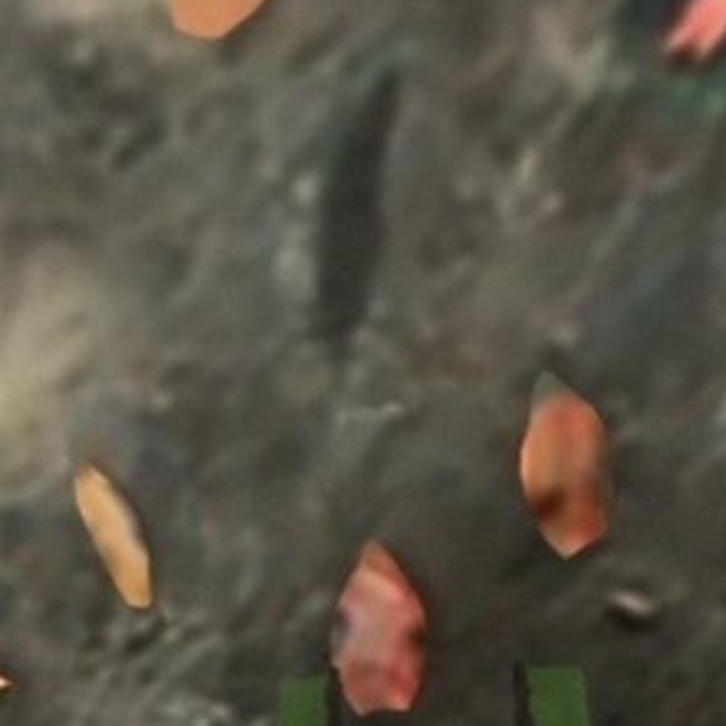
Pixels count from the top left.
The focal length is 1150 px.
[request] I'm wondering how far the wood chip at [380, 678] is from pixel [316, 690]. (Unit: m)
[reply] The distance of pixel [316, 690] from the wood chip at [380, 678] is about 0.02 m.
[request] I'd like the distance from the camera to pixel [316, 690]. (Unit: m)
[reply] Along the camera's viewing axis, pixel [316, 690] is 0.15 m out.
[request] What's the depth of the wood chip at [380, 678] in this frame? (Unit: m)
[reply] The wood chip at [380, 678] is at a depth of 0.17 m.
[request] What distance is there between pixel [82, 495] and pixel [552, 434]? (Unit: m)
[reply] Between pixel [82, 495] and pixel [552, 434], the distance is 0.07 m.
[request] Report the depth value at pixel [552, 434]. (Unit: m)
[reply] Measured from the camera, pixel [552, 434] is 0.16 m away.
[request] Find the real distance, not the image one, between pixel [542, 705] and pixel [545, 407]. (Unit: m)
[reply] A straight line from pixel [542, 705] to pixel [545, 407] would be 0.04 m long.
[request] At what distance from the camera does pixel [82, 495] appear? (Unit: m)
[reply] In this image, the depth of pixel [82, 495] is roughly 0.16 m.
